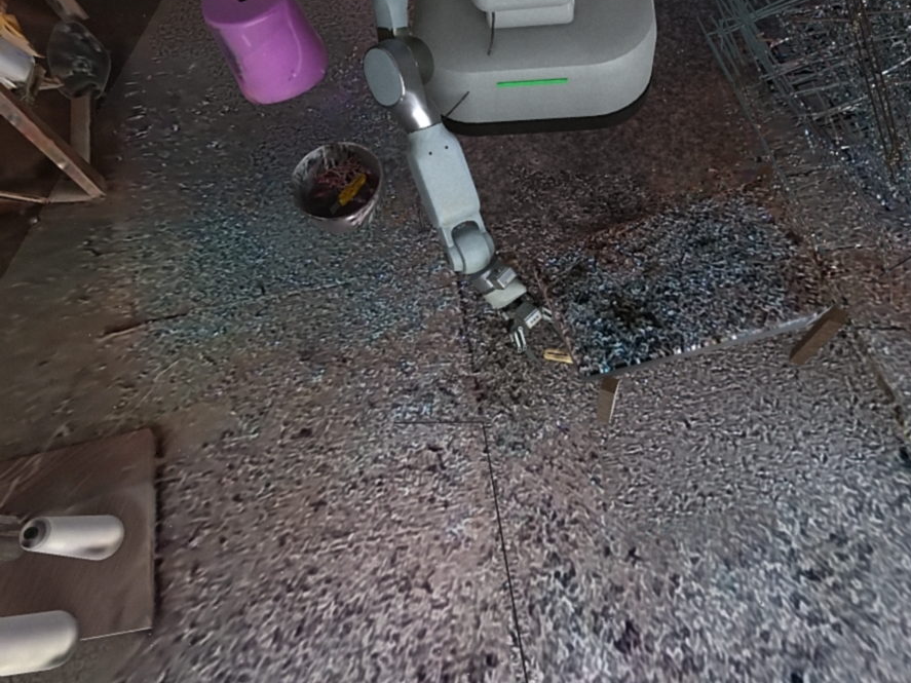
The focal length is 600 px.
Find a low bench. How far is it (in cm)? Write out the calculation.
Position in the image: (655, 279)
Endpoints: (564, 342), (813, 260)
Apparent span = √((813 - 564)² + (342 - 260)²) = 262 px
Real span ≈ 47.9 cm
Depth = focal length · real span / apparent span = 600 · 47.9 / 262 = 109.7 cm
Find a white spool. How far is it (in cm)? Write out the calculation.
Position in the image: (47, 651)
Endpoints: (35, 613), (43, 670)
Apparent span = √((43 - 35)² + (670 - 613)²) = 58 px
Real span ≈ 10.4 cm
Depth = focal length · real span / apparent span = 600 · 10.4 / 58 = 107.6 cm
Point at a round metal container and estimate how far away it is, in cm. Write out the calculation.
Position in the image: (318, 163)
Endpoints: (290, 197), (383, 179)
Apparent span = √((383 - 290)² + (197 - 179)²) = 95 px
Real span ≈ 22.9 cm
Depth = focal length · real span / apparent span = 600 · 22.9 / 95 = 144.6 cm
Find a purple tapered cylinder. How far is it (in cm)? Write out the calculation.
Position in the image: (249, 39)
Endpoints: (222, 54), (304, 12)
Apparent span = √((304 - 222)² + (54 - 12)²) = 92 px
Real span ≈ 24.4 cm
Depth = focal length · real span / apparent span = 600 · 24.4 / 92 = 159.1 cm
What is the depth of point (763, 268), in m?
1.10
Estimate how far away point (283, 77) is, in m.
1.64
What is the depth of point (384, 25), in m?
1.06
